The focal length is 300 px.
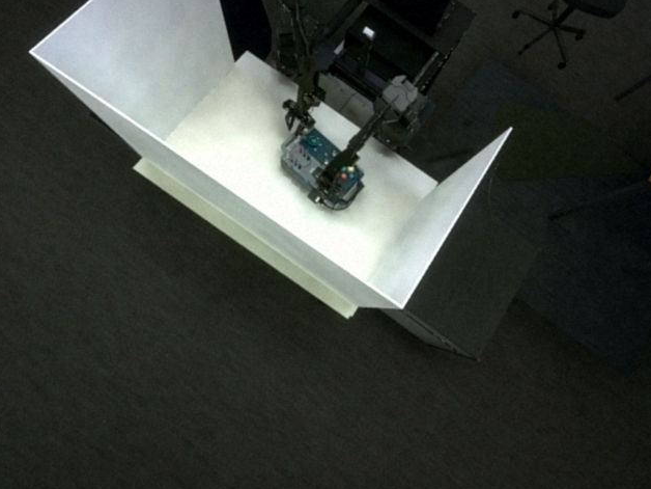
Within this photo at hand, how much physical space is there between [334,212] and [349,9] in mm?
991

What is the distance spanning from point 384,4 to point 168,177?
131.8cm

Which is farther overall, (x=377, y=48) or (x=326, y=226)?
(x=377, y=48)

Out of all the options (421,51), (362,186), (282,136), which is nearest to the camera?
(362,186)

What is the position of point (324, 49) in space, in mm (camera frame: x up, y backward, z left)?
(912, -1424, 2)

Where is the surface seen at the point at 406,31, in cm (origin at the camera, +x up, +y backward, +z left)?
(108.3, -155.1, -41.5)

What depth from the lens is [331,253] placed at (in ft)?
4.462

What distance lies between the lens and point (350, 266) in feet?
4.458

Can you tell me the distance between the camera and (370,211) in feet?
4.640

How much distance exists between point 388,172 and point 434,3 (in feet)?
2.461

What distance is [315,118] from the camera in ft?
4.821

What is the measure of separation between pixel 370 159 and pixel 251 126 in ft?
1.914

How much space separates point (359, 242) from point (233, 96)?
2.995 ft

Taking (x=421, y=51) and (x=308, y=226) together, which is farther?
(x=421, y=51)

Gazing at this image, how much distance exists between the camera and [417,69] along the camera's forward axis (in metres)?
1.518

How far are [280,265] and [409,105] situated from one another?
793 millimetres

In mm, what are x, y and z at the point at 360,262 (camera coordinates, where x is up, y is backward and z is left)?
(-78, -1367, -156)

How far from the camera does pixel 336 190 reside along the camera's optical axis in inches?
47.36

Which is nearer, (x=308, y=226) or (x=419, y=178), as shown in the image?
(x=308, y=226)

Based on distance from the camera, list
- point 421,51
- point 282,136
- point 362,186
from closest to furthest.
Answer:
point 362,186
point 282,136
point 421,51

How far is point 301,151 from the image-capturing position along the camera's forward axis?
132.0cm

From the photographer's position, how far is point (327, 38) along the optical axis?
4.708ft

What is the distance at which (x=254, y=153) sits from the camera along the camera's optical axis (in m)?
1.407
